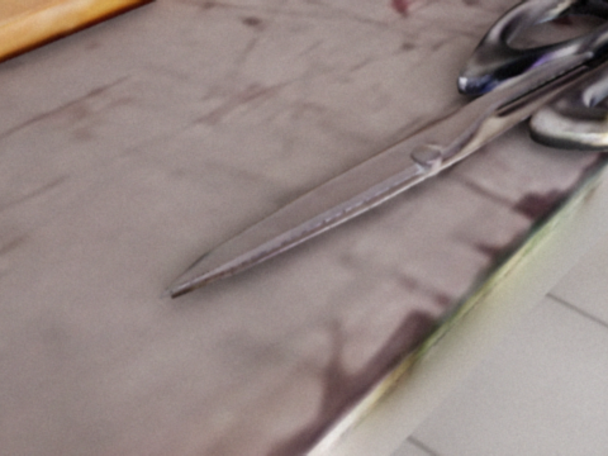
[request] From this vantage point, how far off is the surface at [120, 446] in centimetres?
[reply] 26.7 cm
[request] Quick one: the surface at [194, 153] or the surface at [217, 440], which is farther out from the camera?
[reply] the surface at [194, 153]
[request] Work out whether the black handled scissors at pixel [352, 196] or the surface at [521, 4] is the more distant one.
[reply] the surface at [521, 4]
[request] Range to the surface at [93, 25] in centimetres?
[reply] 40.7 cm
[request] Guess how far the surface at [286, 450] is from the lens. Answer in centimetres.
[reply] 26.5 cm
